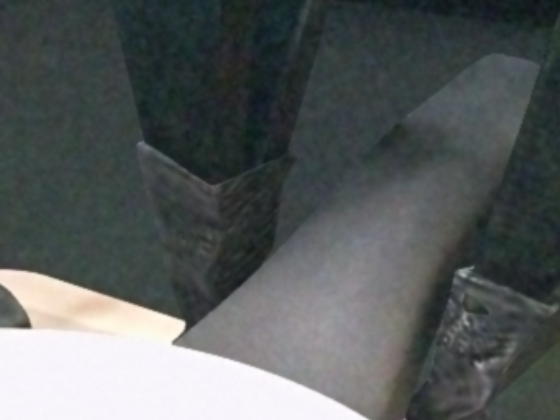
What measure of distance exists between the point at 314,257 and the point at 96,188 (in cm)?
22.9

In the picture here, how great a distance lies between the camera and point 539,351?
30.8 cm

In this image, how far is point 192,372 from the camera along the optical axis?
29.1 centimetres

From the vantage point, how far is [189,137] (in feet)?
0.995

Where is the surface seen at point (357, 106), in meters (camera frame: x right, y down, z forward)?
(0.018, -0.024, 0.570)

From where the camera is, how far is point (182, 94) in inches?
11.83

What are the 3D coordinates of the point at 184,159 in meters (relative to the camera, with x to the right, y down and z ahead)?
(-0.012, -0.006, 0.305)

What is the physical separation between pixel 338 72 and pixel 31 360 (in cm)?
29.8

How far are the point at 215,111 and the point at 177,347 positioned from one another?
0.098ft

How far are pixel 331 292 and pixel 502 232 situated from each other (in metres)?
0.027

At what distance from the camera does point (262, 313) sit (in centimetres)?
30.4

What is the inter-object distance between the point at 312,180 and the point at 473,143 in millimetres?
212

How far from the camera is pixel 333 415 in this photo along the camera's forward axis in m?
0.281

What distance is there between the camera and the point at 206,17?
0.960 ft

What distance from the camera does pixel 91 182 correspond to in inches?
21.17

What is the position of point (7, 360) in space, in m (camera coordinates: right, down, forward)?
(-0.033, 0.018, 0.296)

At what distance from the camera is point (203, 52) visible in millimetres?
296
